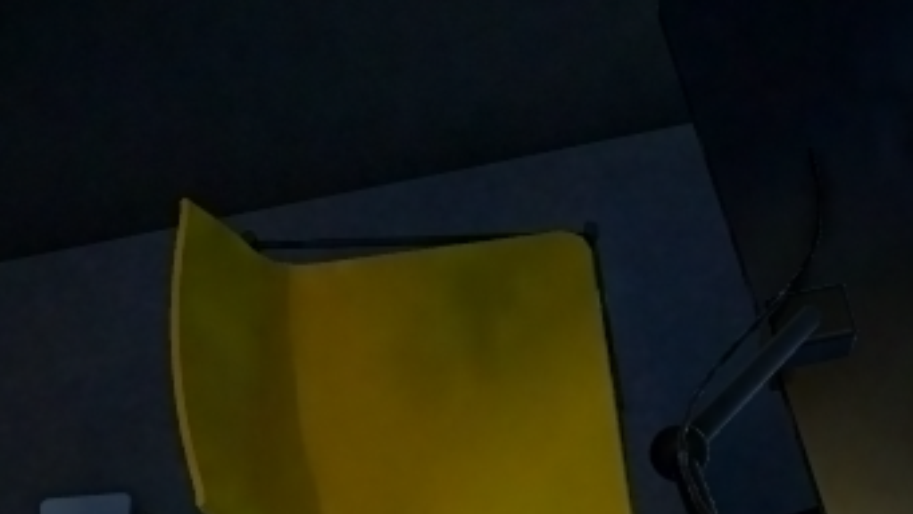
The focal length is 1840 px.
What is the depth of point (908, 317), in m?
1.806
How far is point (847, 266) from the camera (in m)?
1.825
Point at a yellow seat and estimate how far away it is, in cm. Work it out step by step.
Pixel: (491, 429)
Opposite edges: (182, 436), (626, 462)
Size in the image = sqrt((626 - 182)**2 + (462 - 436)**2) = 445 px
True size ~ 49.3 cm
Depth = focal length * true size / size in the image = 1840 * 49.3 / 445 = 203.8 cm
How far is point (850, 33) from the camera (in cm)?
191.5
